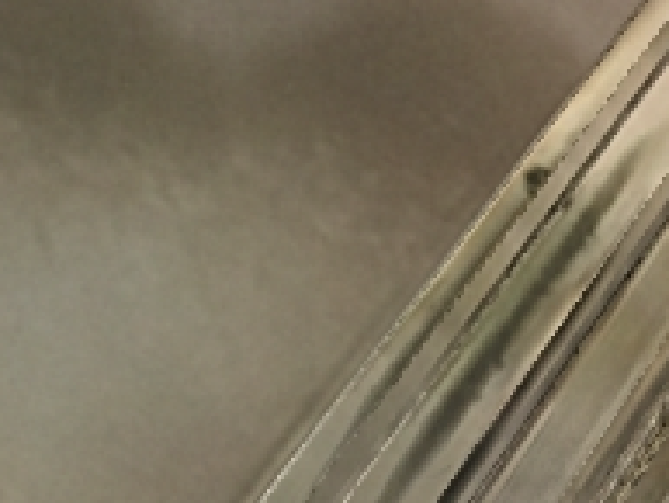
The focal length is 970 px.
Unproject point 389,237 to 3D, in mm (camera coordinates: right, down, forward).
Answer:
(15, -4, 292)

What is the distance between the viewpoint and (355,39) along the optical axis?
302mm

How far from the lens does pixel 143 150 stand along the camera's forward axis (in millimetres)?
272

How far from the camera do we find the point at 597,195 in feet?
1.037

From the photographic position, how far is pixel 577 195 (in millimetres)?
314

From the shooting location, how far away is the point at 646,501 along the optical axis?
32.3 cm

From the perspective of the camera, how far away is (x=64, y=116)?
0.267m

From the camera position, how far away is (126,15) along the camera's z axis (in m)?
0.279

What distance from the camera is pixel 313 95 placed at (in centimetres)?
29.3

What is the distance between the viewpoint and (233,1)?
29.2 cm
